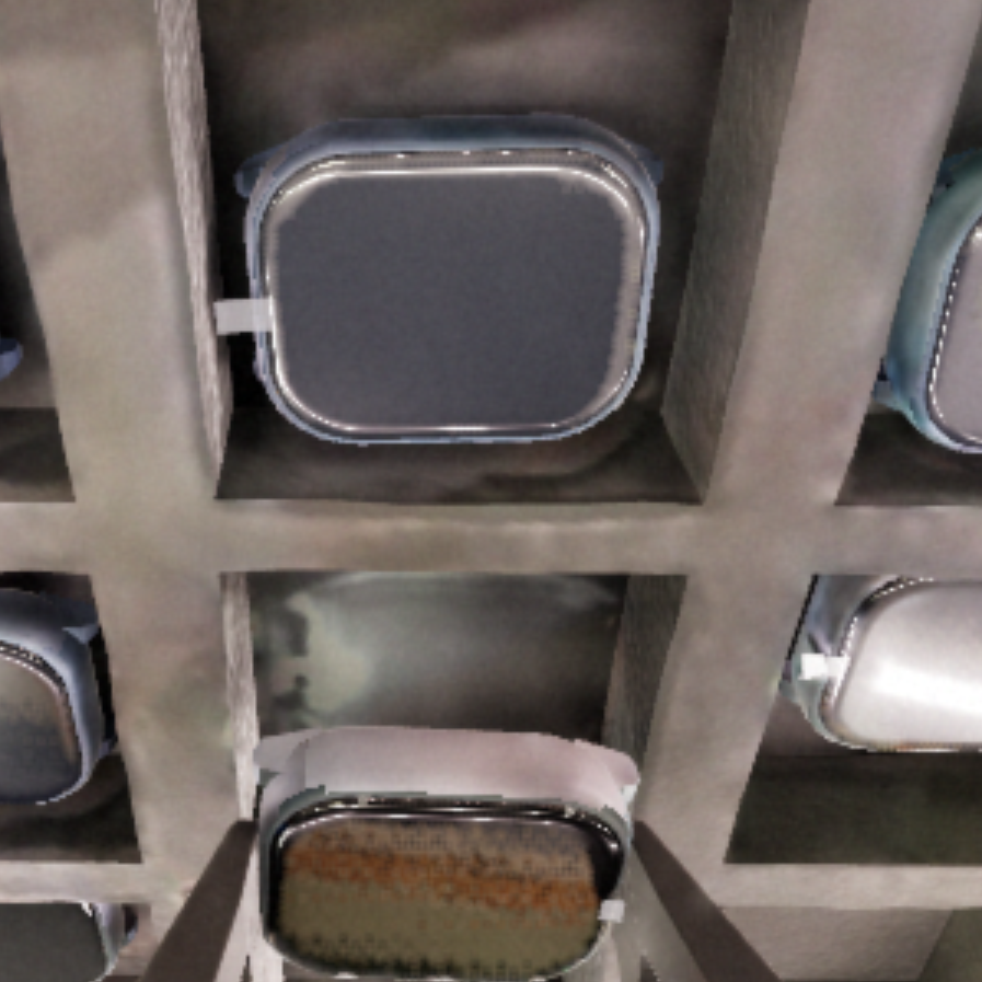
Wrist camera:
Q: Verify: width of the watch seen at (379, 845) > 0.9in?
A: Yes.
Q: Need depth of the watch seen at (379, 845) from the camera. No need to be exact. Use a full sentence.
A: The camera sees the watch seen at (379, 845) at a depth of 5in.
